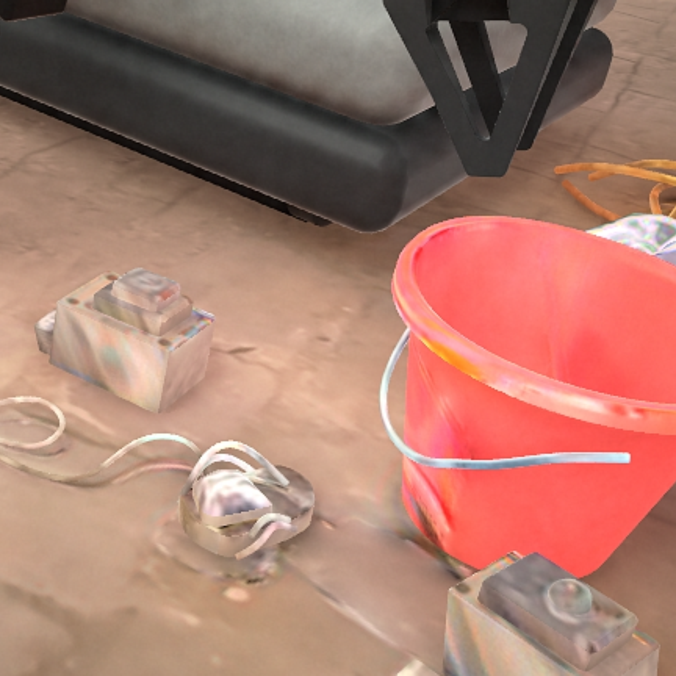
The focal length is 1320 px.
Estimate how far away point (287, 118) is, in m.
0.868
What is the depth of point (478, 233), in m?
0.686
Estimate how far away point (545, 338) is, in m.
0.715
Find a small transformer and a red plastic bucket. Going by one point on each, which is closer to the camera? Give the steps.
Small transformer: at (89, 324), depth: about 71.3 cm
Red plastic bucket: at (582, 396), depth: about 54.4 cm
Compare the depths: 54.4 < 71.3
Closer to the camera: red plastic bucket
